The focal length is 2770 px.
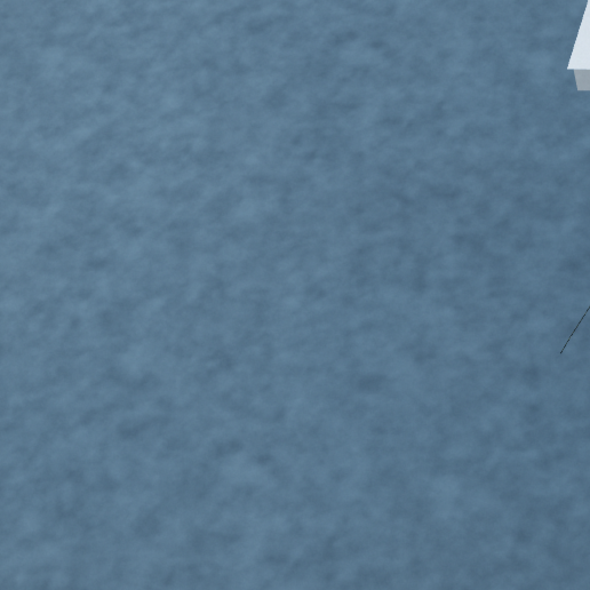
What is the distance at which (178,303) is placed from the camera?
8.843 ft

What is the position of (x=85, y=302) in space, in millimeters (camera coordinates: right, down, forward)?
(-206, 7, 2722)

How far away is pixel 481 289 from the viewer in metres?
2.626

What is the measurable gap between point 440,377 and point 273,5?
56.0 centimetres

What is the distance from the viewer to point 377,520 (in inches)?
97.53

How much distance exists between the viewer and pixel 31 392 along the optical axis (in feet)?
8.730

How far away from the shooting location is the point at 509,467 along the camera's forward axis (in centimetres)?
248.5

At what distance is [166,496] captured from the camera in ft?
8.350

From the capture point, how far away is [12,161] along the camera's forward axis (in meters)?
2.872

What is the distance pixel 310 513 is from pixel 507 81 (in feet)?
1.794

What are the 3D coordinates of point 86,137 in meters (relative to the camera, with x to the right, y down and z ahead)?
(-0.216, -0.163, 2.872)

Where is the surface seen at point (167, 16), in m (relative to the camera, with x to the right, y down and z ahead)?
(-0.137, -0.298, 2.966)

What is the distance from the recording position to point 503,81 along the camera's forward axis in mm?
2798

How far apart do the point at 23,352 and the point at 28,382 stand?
3.9 centimetres

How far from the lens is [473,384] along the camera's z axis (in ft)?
8.379
